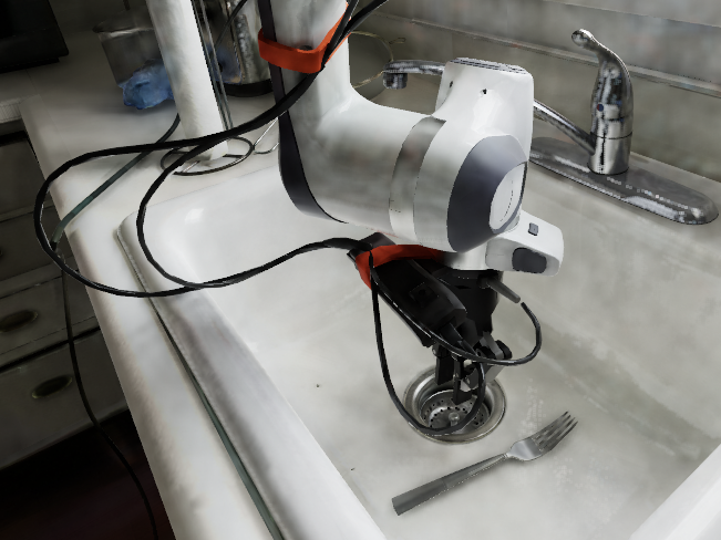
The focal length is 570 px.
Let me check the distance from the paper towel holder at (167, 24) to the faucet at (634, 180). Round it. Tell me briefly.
About 0.58 m.
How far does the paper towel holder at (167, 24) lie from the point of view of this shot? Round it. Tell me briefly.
Estimated at 0.70 m.
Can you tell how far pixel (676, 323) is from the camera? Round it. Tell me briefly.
Roughly 0.53 m.
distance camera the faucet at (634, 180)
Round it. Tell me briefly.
Depth: 0.58 m.
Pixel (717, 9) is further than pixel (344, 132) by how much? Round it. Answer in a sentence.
Depth difference is 0.13 m.
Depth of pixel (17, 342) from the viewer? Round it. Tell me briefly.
Estimated at 1.41 m.
